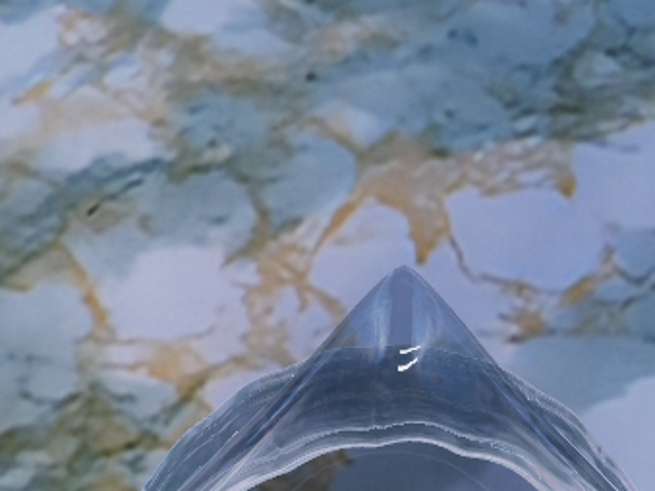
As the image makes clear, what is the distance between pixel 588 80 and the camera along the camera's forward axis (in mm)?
183

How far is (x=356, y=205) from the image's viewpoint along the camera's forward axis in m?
0.182

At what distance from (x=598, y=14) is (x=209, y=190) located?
0.110 m

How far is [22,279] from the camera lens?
0.610 ft

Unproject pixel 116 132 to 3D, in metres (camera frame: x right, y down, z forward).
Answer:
(-0.050, -0.028, 0.191)

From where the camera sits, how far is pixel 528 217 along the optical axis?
0.178m

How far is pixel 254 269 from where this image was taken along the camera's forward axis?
0.182 metres

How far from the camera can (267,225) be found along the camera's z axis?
0.183 metres

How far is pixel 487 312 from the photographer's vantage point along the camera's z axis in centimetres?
17.5

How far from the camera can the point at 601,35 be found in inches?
7.29

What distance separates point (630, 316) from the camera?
17.1 centimetres

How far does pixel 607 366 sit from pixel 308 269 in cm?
7.4

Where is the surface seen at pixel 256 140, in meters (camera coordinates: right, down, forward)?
(-0.017, -0.026, 0.188)

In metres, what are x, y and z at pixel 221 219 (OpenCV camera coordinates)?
(-0.024, -0.007, 0.185)
